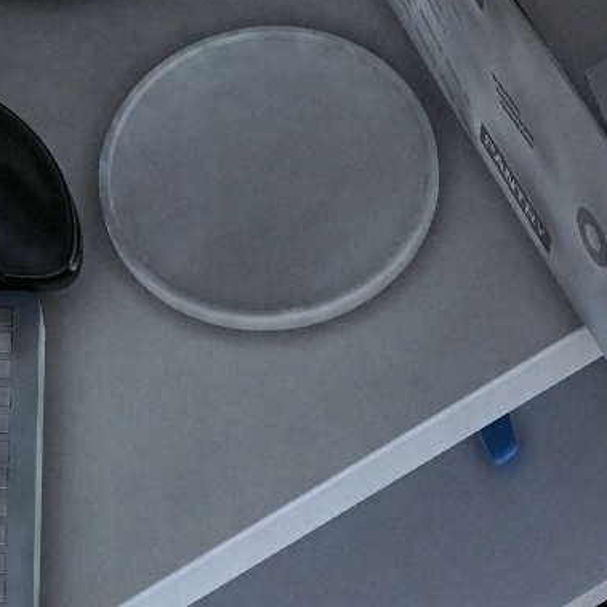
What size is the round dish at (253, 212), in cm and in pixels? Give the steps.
Physical size ≈ 11.5 cm
Opposite edges: (99, 177), (438, 177)
Size in pixels = 438 - 99 = 339 px
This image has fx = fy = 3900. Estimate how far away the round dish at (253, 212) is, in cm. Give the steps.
Distance = focal length · physical size / size in pixels = 3900 · 11.5 / 339 = 132.3 cm
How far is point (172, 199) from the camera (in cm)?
131.5
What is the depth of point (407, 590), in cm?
145.9
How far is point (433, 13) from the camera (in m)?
1.289
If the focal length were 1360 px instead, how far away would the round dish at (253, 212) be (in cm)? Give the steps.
Distance = focal length · physical size / size in pixels = 1360 · 11.5 / 339 = 46.1 cm
